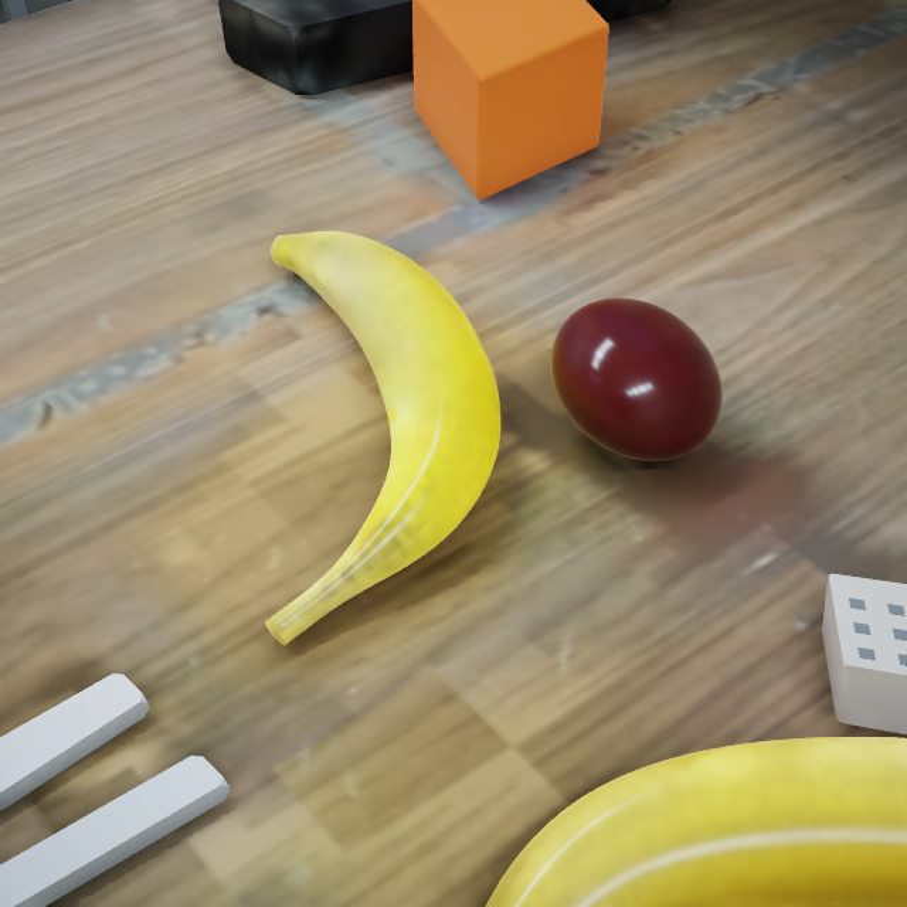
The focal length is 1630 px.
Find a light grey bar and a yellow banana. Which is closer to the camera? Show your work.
Light grey bar: at (75, 865), depth: about 37.6 cm
Yellow banana: at (397, 322), depth: about 48.7 cm
Depths: 37.6 < 48.7
Closer to the camera: light grey bar
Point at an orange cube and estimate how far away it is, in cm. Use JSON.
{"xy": [479, 58], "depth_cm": 55.8}
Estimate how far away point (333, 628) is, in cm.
43.6
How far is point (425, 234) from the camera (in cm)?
57.5
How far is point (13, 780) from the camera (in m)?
0.40
